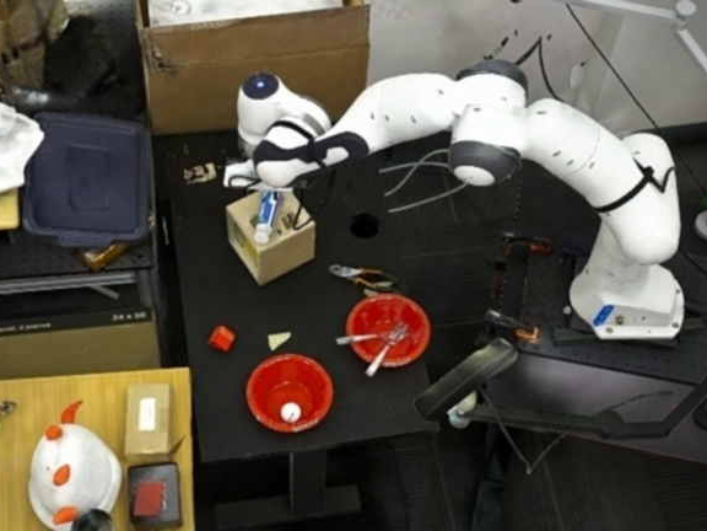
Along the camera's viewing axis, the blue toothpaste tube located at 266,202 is 2.51 m out.
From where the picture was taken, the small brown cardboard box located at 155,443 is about 2.31 m away.
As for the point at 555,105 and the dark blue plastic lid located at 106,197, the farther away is the dark blue plastic lid located at 106,197.
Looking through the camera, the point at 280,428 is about 2.36 m away.
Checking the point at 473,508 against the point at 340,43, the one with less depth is the point at 340,43.
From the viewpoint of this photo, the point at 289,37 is 2.57 m away.
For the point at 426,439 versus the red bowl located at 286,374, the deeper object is the point at 426,439.
